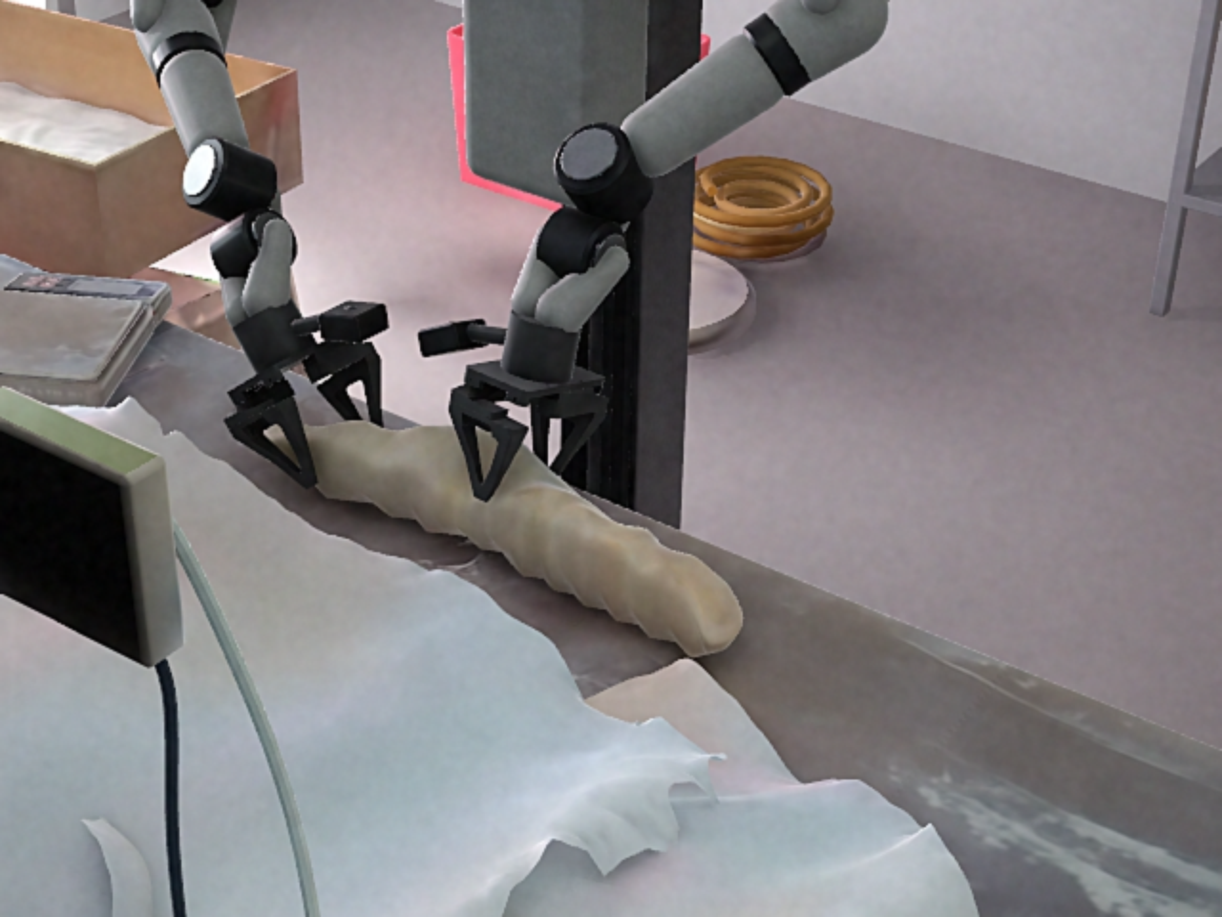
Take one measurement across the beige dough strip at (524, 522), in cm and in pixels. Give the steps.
Actual span ≈ 8.1 cm
Opposite edges: (508, 560), (548, 468)
Span in the image = √((548 − 508)² + (560 − 468)²) = 100 px
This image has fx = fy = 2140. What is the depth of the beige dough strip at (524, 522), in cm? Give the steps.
Depth = focal length × actual span ÷ span in the image = 2140 × 8.1 ÷ 100 = 173.3 cm
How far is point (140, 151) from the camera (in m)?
2.682
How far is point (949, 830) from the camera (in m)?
1.449
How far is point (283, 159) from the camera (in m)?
2.941
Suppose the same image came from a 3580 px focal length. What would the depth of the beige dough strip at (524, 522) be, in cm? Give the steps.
Depth = focal length × actual span ÷ span in the image = 3580 × 8.1 ÷ 100 = 290.0 cm
